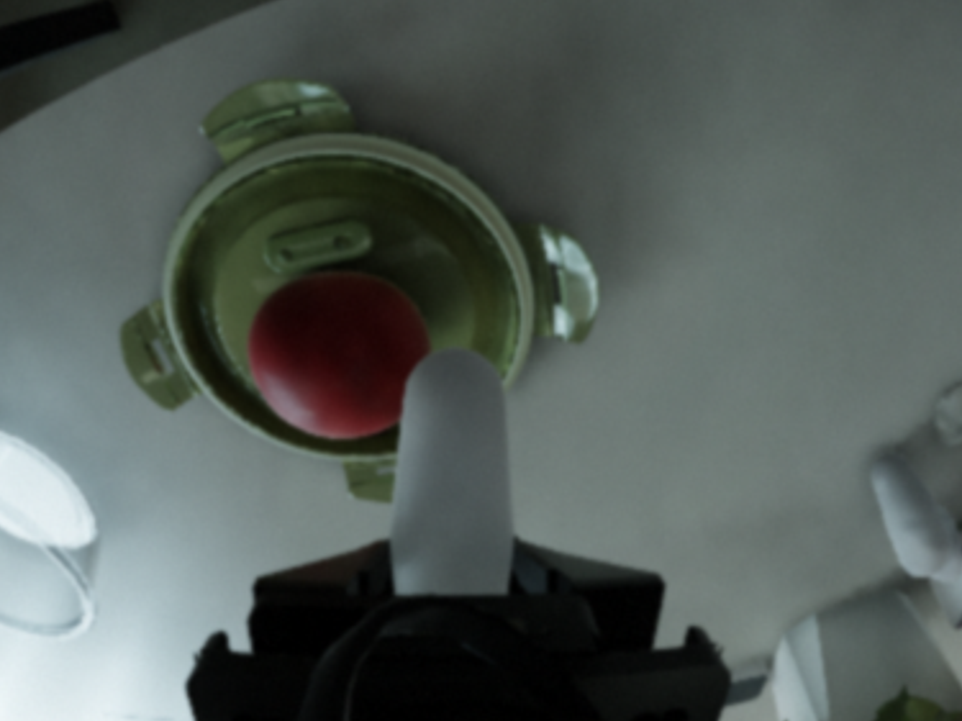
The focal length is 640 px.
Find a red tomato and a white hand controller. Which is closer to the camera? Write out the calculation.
Red tomato: pixel (309, 329), depth ≈ 21.5 cm
White hand controller: pixel (455, 458), depth ≈ 16.0 cm
Compare the depths: 16.0 < 21.5
Closer: white hand controller
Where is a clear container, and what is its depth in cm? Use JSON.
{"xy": [14, 560], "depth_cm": 38.7}
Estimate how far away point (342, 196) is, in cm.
23.4
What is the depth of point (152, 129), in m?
0.225
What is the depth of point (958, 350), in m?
0.276
